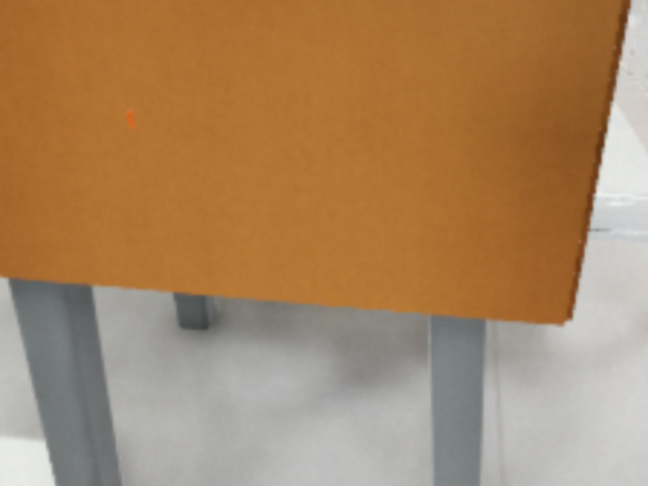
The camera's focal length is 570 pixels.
The offset in depth of the spot at [250, 56] relative to the spot at [530, 4] is thirty-three millimetres.
The spot at [201, 472] has a depth from the camera of four hundred seventy-six millimetres.
Between the furniture at pixel [62, 363] and the spot at [403, 342], the distance is two hundred ninety-five millimetres.
The furniture at pixel [62, 363] is at a depth of three hundred sixty-six millimetres.
The spot at [363, 30] appears at a camera distance of one hundred seventy-seven millimetres.
Straight-line distance, the spot at [201, 472] to the spot at [250, 56]: three hundred sixty-seven millimetres.
The spot at [363, 30] and the spot at [412, 18] are seventeen millimetres apart.
